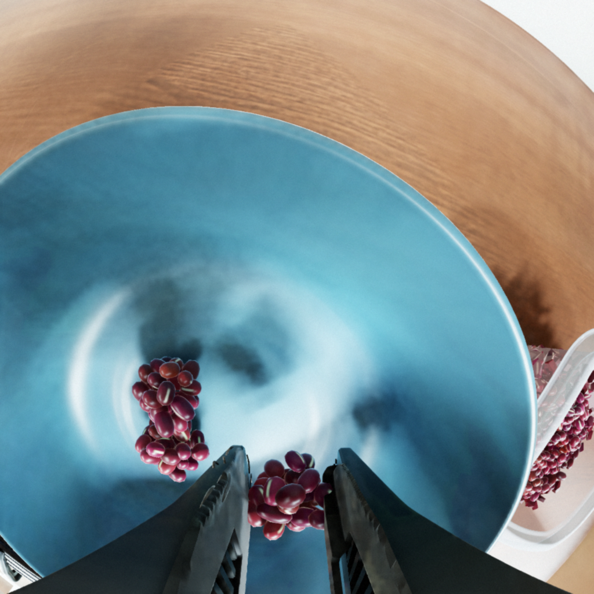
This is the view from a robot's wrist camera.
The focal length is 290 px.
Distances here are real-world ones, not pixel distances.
If I drew a straight line from the point at column 58, row 366 to the point at column 416, row 3, how long would it be?
=> 0.310 m
If I drew a straight line from the point at column 580, row 424 to the point at column 336, row 25, how long would it be?
=> 0.303 m
If I drew a straight line from the point at column 552, row 272 to the point at column 394, row 353, how long would it be?
=> 0.164 m
How far is the point at column 552, row 272 from me, looking through this camera?
=> 0.150 m
Determine whether the point at column 580, row 424 or the point at column 58, row 366 is closer to the camera.
=> The point at column 58, row 366
what depth is the point at column 416, row 3 at
=> 0.128 m
The point at column 394, row 353 further away than the point at column 336, row 25? Answer yes or no.
=> No
